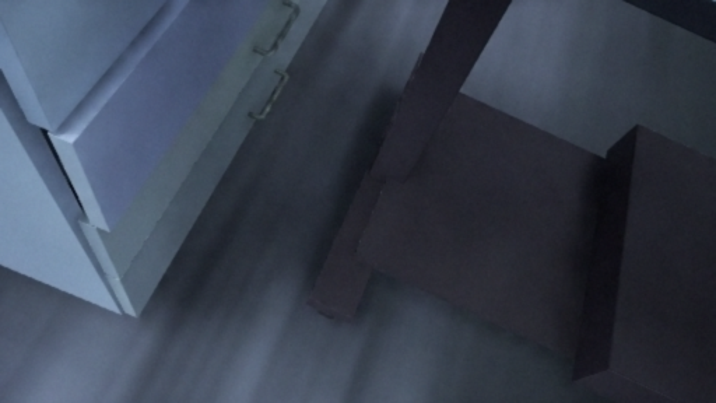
In camera coordinates, the spot at column 534, row 109 has a depth of 120.2 cm.
The camera sees the drawer at column 182, row 203 at a depth of 68.9 cm.
The distance from the camera to the spot at column 266, row 21 is 71.9 cm.
A straight line from the spot at column 351, row 4 to the spot at column 548, row 175 would be 60.6 cm long.
Along the camera's viewing axis, the spot at column 548, row 175 is 96.1 cm out.
